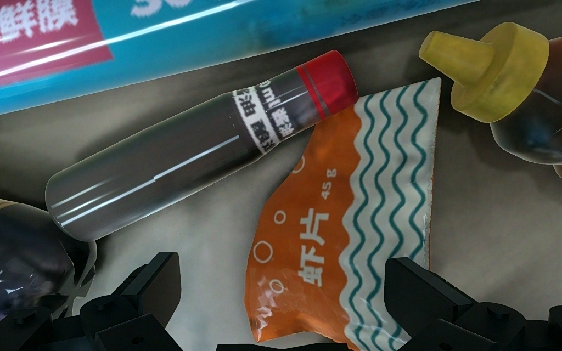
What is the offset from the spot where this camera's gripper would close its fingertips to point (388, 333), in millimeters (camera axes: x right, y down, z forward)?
(40, 23, -13)

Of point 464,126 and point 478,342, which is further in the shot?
point 464,126

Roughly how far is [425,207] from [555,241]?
0.10 meters

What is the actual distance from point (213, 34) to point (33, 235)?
0.11 m

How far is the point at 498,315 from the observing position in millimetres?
90

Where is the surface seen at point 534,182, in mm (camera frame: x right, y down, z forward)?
(129, 4, 180)

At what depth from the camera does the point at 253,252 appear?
0.17 metres

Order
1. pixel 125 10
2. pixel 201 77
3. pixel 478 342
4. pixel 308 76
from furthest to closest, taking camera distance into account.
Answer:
pixel 201 77
pixel 308 76
pixel 125 10
pixel 478 342

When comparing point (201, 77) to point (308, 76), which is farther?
point (201, 77)

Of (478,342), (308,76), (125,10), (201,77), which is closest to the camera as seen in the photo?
(478,342)

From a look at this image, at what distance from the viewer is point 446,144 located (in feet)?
0.58

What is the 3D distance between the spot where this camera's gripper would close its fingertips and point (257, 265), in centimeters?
2.1

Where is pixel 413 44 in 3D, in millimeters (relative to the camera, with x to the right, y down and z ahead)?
(62, -62, 167)

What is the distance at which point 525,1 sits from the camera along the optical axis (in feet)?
0.54

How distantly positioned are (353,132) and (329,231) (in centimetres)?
4.6

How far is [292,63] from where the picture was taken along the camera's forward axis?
0.17 meters

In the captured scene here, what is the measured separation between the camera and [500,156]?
0.18 metres

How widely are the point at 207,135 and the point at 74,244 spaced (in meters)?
0.08

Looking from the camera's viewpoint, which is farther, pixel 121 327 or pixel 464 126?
pixel 464 126

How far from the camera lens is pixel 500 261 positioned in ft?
0.62

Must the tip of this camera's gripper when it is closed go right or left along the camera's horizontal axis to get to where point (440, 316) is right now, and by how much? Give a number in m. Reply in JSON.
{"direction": "right", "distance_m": 0.045}

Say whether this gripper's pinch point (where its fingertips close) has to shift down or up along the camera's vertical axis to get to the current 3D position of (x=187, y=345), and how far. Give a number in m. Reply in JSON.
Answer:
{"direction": "down", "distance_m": 0.056}

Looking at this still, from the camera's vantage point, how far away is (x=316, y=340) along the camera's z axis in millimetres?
198

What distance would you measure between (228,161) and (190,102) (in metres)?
0.04

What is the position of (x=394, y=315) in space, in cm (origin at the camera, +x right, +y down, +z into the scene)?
(4.2, 5.1, 13.0)

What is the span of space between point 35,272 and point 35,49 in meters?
0.08

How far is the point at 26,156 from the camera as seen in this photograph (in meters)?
0.18
